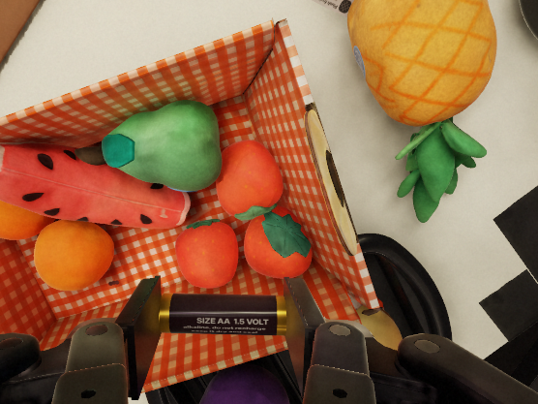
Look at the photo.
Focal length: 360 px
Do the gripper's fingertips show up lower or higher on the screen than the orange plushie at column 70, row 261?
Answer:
Lower.
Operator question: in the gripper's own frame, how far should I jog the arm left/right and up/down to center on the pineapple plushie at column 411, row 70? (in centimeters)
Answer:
10.9 centimeters to the right and 10.3 centimeters up.
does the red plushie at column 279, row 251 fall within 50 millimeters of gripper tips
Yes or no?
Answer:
No.
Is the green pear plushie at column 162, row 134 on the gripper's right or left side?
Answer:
Left.
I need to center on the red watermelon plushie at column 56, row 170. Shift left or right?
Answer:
Left.
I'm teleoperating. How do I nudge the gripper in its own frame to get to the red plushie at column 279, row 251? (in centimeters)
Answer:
3.3 centimeters to the right, 1.0 centimeters down and 10.2 centimeters forward.
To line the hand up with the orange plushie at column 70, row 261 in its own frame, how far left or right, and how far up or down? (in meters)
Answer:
0.108 meters to the left and 0.019 meters down.
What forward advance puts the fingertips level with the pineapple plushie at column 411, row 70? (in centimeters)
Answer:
9.2 centimeters.
